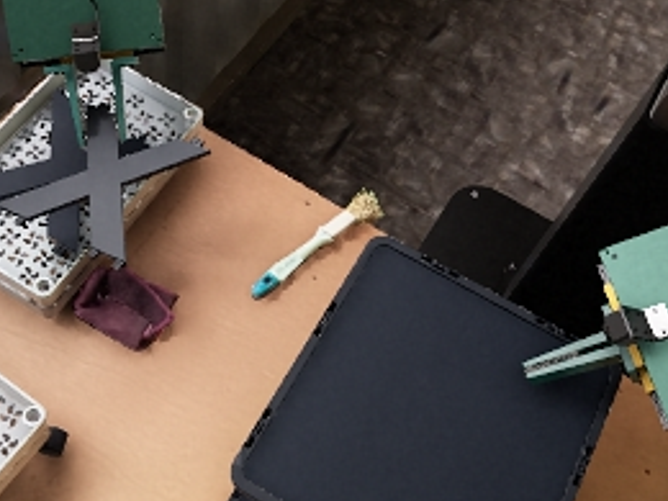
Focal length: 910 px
pixel 474,271 depth estimate: 160 cm
farthest of pixel 291,98 and pixel 342,273: pixel 291,98
the purple cloth @ 127,309 depth from viewpoint: 94 cm
pixel 545,271 z-depth: 130 cm
